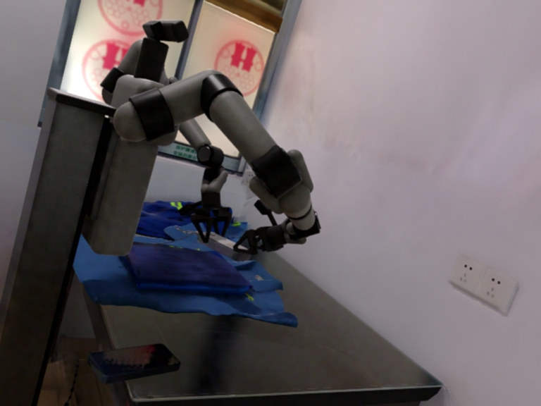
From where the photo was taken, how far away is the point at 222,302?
131.8 cm

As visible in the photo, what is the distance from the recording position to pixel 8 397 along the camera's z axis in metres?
1.062

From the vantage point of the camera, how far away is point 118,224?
104.7 centimetres

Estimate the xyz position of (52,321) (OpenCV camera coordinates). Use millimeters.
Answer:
(-509, 275, 1067)

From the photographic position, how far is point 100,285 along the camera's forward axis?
1180 mm

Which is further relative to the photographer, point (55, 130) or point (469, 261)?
point (469, 261)

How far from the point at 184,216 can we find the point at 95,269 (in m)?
0.693

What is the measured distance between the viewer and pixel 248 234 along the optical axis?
1207 mm

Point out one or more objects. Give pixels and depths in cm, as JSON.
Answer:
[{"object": "dark blue phone", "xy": [107, 368], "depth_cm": 83.4}, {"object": "folded dark blue garment", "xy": [191, 268], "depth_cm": 141.0}, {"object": "white wall socket", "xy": [501, 299], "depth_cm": 116.6}, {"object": "white power bank", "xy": [216, 242], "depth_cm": 129.8}]

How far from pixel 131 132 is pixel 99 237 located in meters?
0.277

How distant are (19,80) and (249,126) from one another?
4.459 feet

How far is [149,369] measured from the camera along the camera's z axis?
874 millimetres

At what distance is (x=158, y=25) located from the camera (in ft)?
3.326

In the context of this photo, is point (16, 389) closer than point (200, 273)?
Yes

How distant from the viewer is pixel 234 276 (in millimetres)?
1460

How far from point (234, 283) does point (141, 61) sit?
0.697m

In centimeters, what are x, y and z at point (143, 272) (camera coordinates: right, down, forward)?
(-35.2, 19.2, 126.6)
